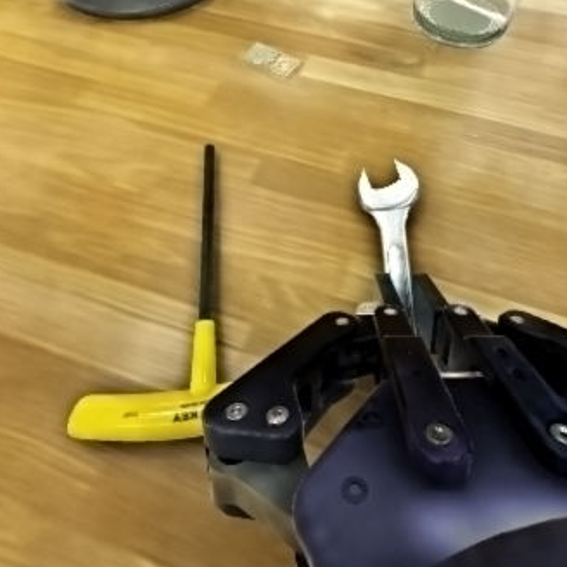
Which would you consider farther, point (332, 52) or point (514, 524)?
point (332, 52)

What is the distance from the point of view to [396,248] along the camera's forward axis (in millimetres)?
166

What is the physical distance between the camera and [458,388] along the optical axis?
0.279 feet

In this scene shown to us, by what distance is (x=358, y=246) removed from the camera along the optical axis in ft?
0.601

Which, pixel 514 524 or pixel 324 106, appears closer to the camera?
pixel 514 524

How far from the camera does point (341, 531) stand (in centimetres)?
6.1

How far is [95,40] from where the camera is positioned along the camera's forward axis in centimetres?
27.6

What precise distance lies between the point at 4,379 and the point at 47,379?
0.064 ft

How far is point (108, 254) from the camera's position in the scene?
0.670 feet

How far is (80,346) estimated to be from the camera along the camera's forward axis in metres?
0.188

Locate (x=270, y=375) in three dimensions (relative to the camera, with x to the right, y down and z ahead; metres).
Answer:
(0.000, 0.022, 0.094)

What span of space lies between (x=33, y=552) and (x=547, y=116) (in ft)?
1.185

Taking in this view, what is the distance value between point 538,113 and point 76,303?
1.042 ft

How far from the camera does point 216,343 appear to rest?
0.584 ft

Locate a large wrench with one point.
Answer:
(393, 232)

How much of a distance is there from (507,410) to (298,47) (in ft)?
0.946

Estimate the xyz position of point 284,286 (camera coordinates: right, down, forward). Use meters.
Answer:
(0.007, -0.003, 0.182)
